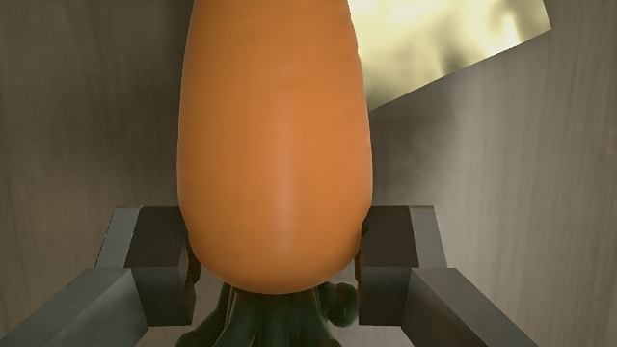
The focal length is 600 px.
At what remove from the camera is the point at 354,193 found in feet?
0.347

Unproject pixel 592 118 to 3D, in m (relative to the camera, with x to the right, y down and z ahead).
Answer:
(0.122, -0.024, 0.258)

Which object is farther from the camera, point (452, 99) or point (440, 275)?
point (452, 99)

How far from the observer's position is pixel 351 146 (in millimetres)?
104

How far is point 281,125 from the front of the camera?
0.097 m

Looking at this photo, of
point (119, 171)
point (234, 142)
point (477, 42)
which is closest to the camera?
point (234, 142)

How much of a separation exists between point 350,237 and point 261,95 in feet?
0.102

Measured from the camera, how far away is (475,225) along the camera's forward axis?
0.897ft

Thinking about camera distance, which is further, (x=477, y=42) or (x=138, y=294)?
(x=477, y=42)

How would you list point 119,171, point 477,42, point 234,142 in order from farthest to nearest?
point 119,171 > point 477,42 > point 234,142

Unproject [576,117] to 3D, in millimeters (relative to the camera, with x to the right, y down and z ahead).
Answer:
(115, -24, 258)

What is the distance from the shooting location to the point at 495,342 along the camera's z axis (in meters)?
0.090

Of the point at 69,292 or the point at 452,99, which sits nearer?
the point at 69,292

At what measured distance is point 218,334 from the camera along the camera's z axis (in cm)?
11.8

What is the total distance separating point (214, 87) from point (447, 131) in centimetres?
17.8

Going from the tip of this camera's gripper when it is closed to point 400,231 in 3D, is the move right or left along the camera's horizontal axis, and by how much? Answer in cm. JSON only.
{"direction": "right", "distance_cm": 2.3}

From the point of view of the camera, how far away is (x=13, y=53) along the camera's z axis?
0.816ft

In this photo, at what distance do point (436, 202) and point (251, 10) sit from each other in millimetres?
191

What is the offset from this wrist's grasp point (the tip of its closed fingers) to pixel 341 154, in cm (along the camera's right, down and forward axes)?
(1.2, -1.3, -2.1)

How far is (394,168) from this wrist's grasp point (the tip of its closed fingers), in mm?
149

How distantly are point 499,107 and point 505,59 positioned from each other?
0.020 meters

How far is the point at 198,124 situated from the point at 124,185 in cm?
17.8

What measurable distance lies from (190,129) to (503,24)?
177 millimetres

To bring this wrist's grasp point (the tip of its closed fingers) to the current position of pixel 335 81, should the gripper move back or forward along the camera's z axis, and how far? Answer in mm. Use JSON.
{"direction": "back", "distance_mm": 23}

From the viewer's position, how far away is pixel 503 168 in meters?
0.265

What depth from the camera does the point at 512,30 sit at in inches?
9.48

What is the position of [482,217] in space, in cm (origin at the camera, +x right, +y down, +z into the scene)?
(7.9, 2.0, 27.2)
